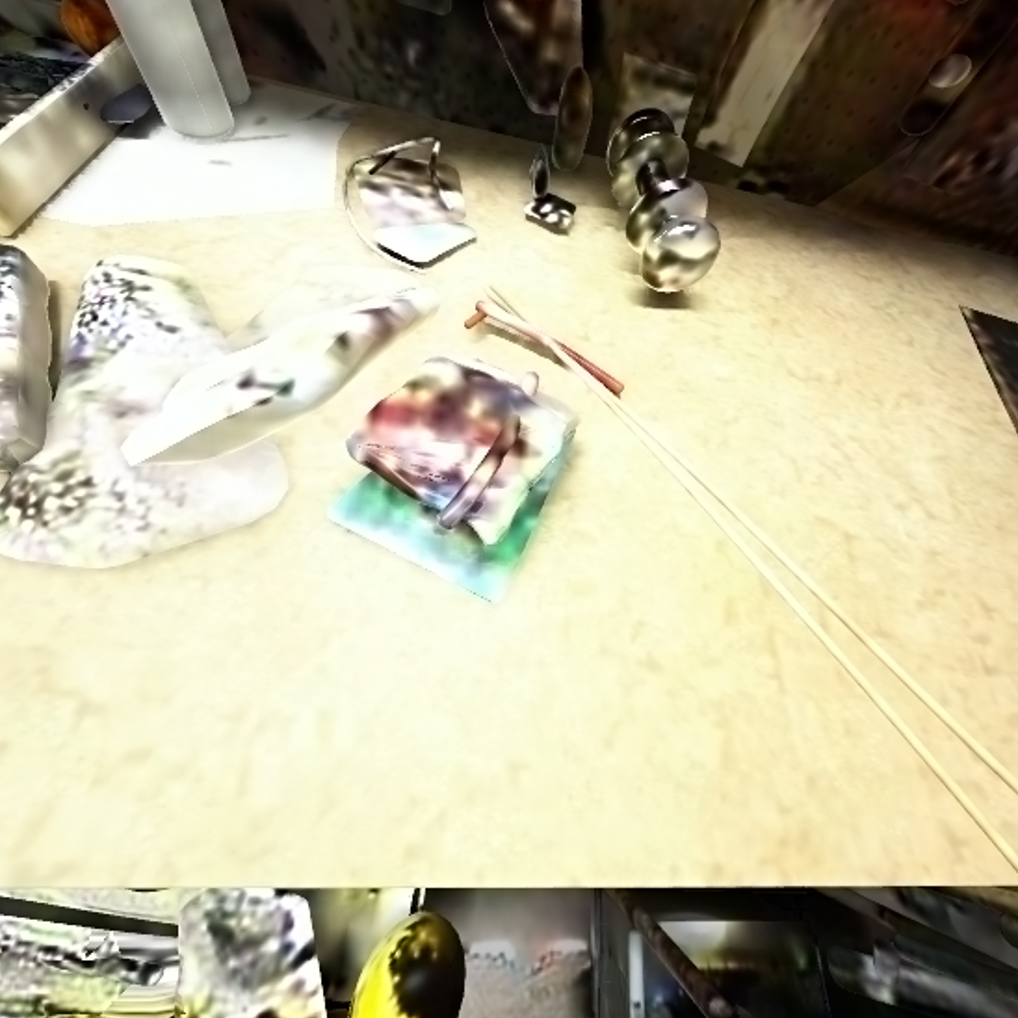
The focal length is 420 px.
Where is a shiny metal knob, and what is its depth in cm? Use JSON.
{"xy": [664, 249], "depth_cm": 30.1}
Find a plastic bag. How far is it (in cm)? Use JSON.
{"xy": [342, 335], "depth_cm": 20.0}
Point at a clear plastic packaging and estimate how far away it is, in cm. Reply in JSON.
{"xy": [383, 177], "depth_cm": 35.5}
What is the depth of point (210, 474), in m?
0.207
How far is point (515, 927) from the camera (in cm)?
83.4
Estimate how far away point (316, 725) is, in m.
0.179
